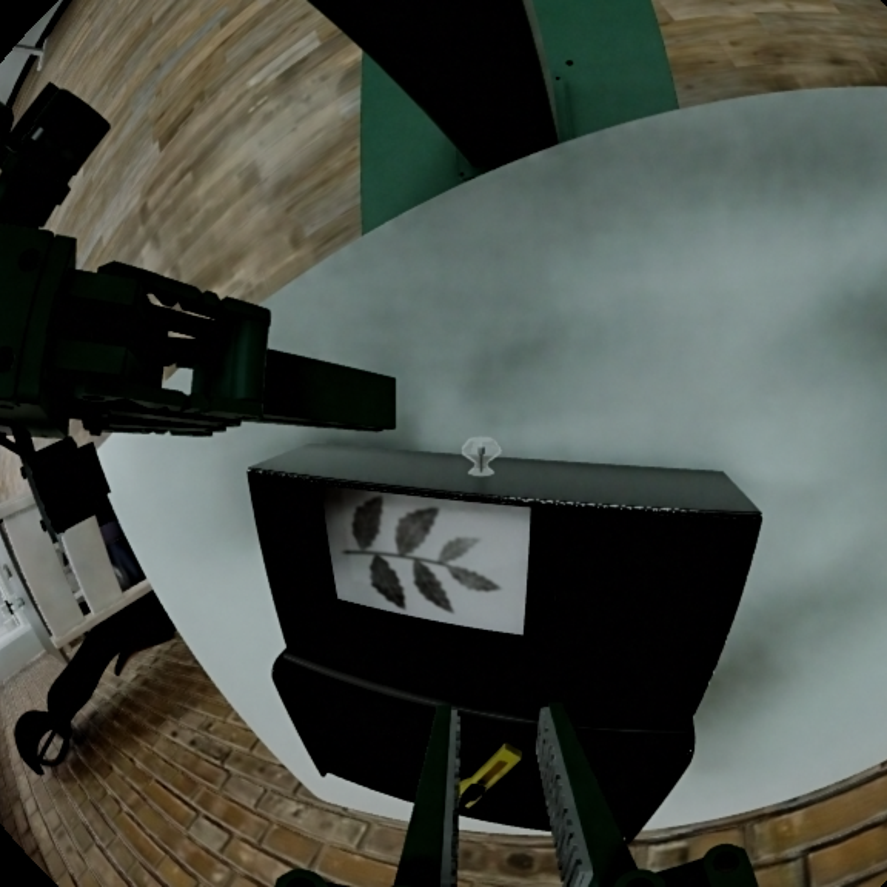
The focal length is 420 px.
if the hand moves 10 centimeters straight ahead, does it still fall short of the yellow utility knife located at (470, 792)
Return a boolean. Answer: False
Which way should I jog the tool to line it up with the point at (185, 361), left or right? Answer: left
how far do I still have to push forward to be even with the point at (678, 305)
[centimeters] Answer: 6.3
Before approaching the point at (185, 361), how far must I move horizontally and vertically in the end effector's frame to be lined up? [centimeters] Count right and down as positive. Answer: [-12.4, -13.0]
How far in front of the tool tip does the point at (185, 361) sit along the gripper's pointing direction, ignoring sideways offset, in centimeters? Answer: 2.9
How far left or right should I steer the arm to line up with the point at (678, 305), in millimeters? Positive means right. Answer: 88
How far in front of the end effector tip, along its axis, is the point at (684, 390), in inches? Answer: 2.8
